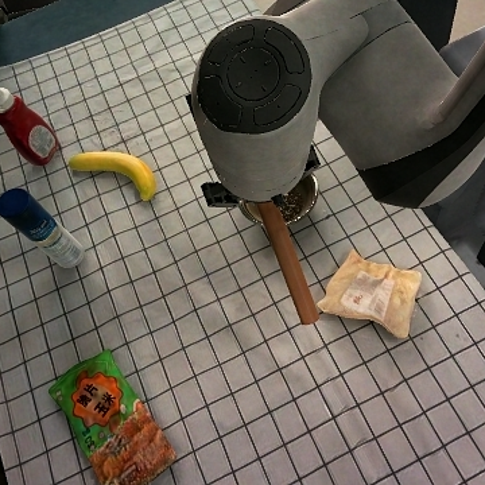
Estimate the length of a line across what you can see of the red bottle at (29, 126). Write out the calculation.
True size: about 6.9 cm
Opposite edges: (12, 144), (40, 116)
Size in pixels = sqrt((40 - 12)^2 + (144 - 116)^2) = 40 px
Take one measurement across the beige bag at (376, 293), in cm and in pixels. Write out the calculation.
True size: about 12.7 cm
Opposite edges: (331, 278), (413, 306)
Size in pixels = sqrt((413 - 331)^2 + (306 - 278)^2) = 87 px
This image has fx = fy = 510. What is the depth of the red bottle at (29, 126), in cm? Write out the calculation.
Distance = focal length * true size / size in pixels = 510 * 6.9 / 40 = 88.0 cm
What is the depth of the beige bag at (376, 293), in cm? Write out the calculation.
Distance = focal length * true size / size in pixels = 510 * 12.7 / 87 = 74.4 cm
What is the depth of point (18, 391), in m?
0.76
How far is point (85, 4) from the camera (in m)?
1.16
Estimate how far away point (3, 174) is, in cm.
95.4
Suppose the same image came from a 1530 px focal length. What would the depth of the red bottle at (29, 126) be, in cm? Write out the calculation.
Distance = focal length * true size / size in pixels = 1530 * 6.9 / 40 = 263.9 cm
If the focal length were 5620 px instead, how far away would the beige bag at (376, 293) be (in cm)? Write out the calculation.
Distance = focal length * true size / size in pixels = 5620 * 12.7 / 87 = 820.4 cm
